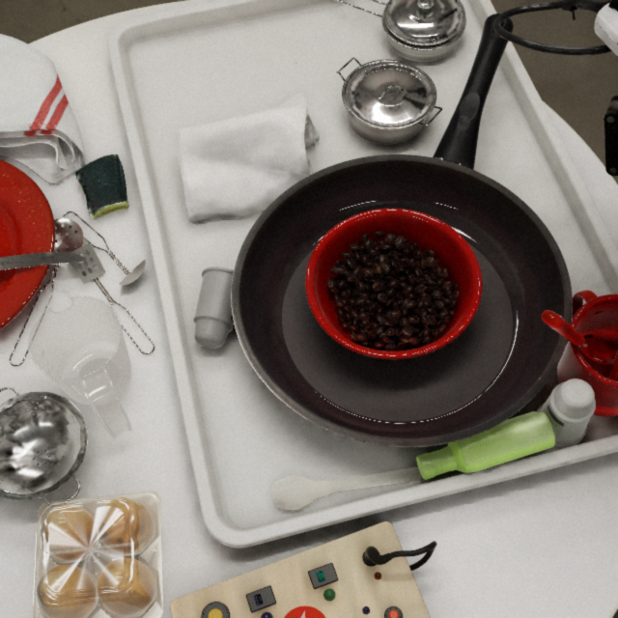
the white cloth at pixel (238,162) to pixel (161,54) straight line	8.7 inches
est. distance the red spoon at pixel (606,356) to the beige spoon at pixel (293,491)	12.5 inches
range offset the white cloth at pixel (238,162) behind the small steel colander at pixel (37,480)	5.3 inches
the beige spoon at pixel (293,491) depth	30.3 inches
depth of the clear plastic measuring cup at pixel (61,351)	32.5 inches
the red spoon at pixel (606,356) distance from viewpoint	31.9 inches
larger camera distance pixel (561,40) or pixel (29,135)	pixel (561,40)
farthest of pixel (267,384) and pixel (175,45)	pixel (175,45)
